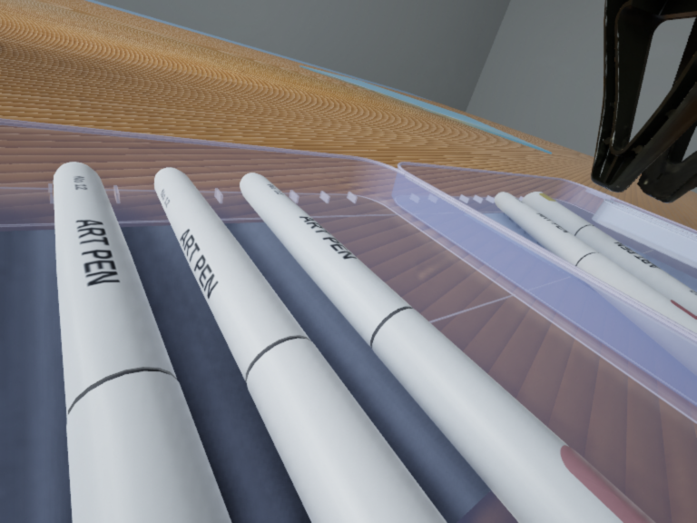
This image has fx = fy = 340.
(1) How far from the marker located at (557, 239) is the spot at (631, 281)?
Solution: ~4 cm
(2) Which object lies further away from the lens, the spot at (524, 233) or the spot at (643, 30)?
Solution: The spot at (524, 233)
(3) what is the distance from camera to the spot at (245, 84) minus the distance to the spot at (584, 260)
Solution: ~27 cm
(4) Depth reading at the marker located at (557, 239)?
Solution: ~15 cm
